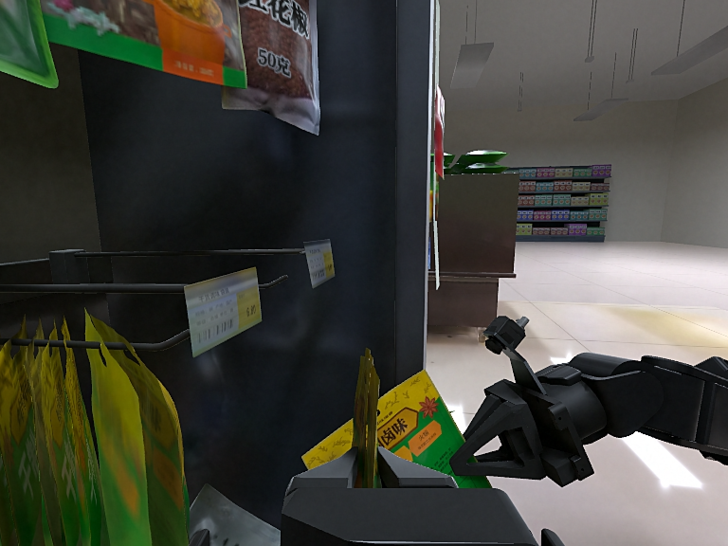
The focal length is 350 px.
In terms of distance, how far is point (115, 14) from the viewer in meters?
0.204

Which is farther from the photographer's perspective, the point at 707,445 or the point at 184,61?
the point at 707,445

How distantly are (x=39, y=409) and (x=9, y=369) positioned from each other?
0.030m

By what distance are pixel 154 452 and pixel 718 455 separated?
0.576m

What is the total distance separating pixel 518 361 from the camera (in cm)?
34.6

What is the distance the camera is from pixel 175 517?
0.191m

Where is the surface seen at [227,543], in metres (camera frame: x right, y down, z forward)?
(-0.136, 0.271, 0.353)

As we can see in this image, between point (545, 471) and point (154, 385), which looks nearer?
point (154, 385)

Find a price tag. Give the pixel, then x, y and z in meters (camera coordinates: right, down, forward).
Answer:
(215, 299), at (-0.077, 0.013, 0.182)

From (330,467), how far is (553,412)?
24.0cm

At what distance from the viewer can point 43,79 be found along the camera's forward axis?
6.76 inches

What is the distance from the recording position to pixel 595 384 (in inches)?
12.78

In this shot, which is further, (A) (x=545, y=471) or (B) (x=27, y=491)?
(A) (x=545, y=471)

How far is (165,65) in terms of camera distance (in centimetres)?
23.3

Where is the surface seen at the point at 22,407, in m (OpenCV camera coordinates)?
(-0.223, 0.088, 0.229)

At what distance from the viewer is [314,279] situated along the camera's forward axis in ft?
1.086

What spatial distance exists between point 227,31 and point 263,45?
3.8 cm

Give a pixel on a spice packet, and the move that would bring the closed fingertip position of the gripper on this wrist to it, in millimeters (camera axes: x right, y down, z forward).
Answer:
(95, 526), offset (-150, 42, 6)

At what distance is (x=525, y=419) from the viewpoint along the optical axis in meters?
0.319
